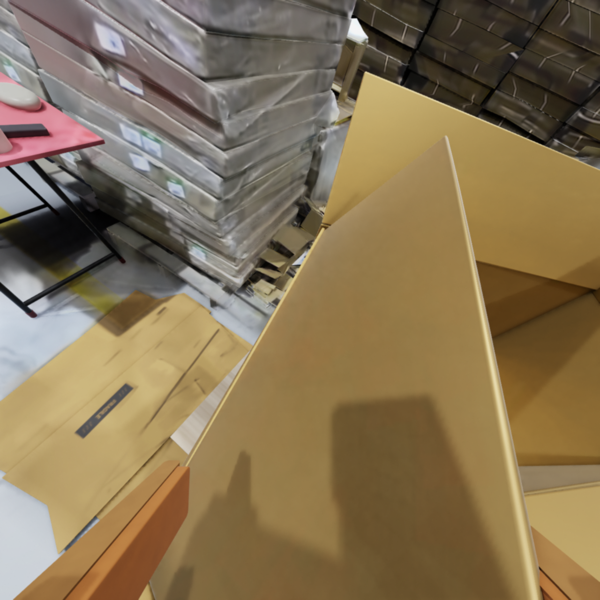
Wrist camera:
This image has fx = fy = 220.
Estimate how far from the lens the black rectangular bar located at [30, 130] is.
716mm

So how far away from us is the point at [318, 109] in this picture?
1247mm

How far away from the viewer does the point at [228, 271] sit?
1299mm

